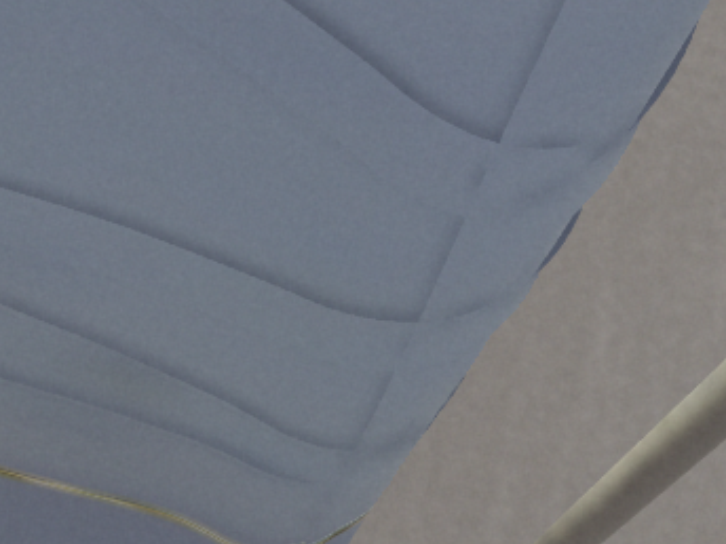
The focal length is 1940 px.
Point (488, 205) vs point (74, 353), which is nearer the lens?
Point (488, 205).
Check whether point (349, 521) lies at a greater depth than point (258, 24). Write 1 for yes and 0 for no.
1
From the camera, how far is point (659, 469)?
31.0 inches.
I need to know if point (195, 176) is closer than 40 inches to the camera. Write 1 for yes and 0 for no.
1
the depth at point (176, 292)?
33.8 inches.
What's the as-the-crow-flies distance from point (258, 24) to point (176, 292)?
9.9 inches.
